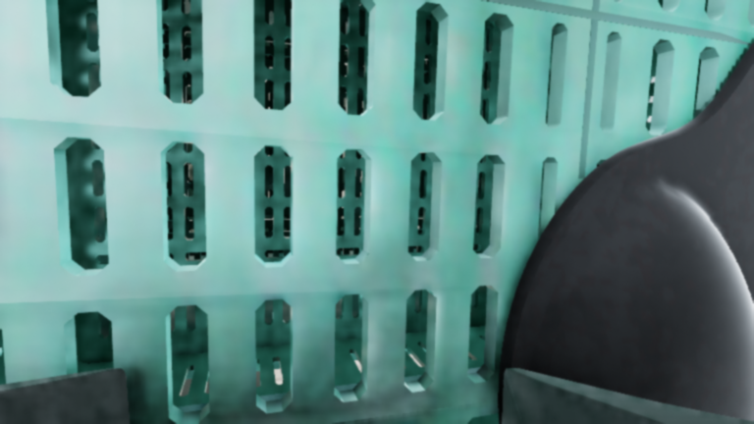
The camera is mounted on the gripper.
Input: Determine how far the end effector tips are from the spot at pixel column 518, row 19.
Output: Estimated at 0.095 m.
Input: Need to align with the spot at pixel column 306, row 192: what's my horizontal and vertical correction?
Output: Jog 0.003 m left and 0.038 m up.
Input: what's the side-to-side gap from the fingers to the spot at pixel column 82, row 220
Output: 0.192 m left or so.
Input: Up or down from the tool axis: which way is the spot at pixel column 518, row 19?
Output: It's up in the gripper's frame.
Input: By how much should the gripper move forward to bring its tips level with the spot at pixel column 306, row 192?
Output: Around 0.014 m to go.
